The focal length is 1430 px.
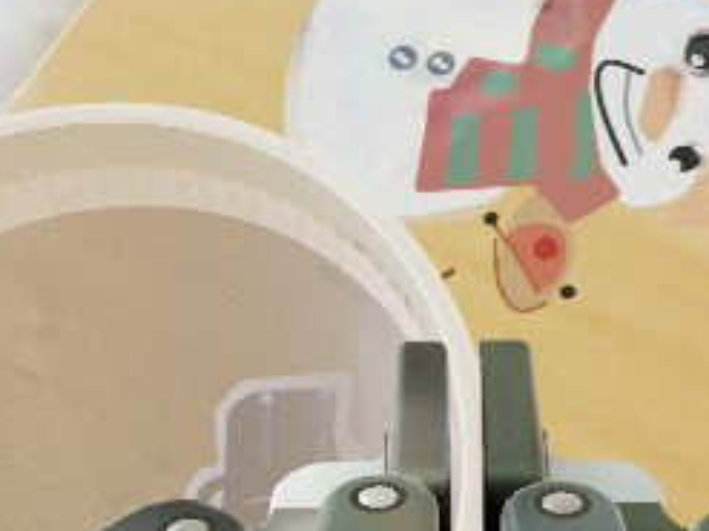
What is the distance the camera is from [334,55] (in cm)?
38.3

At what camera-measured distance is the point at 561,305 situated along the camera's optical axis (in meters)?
0.337

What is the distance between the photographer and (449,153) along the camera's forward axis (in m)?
0.362

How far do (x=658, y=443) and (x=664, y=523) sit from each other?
176mm

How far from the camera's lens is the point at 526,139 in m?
0.361

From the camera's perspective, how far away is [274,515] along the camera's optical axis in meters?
0.150

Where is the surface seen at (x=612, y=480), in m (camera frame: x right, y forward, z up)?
(0.028, 0.154, -0.023)

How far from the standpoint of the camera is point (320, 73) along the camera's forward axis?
0.381 metres

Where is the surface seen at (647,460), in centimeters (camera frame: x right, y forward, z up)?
(6.6, 31.5, -4.4)

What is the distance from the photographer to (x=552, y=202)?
35.1cm

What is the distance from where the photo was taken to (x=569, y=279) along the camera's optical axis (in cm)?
34.0

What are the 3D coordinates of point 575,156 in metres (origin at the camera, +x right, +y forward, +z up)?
(0.055, 0.356, 0.027)

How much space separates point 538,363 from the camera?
0.331 metres
